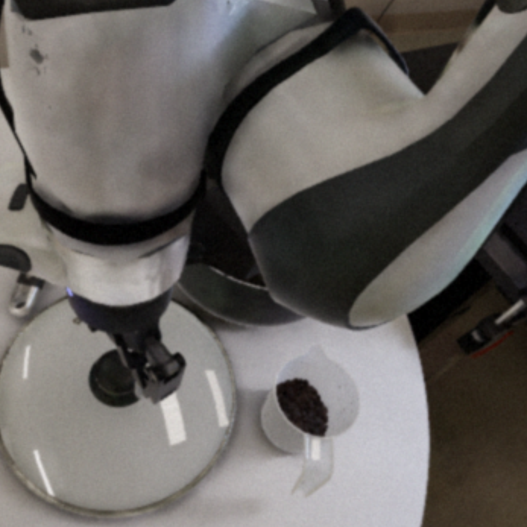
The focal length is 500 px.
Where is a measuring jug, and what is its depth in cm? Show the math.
Location: (342, 397)
Opposite edges: (265, 401), (342, 435)
Size in the image = √((342 − 265)² + (435 − 401)²) = 84 px
Real size ≈ 7.9 cm
Depth = focal length × real size / size in the image = 500 × 7.9 / 84 = 47.0 cm
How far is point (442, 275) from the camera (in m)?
0.193
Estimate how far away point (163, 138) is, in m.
0.198
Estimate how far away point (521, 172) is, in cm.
17.3
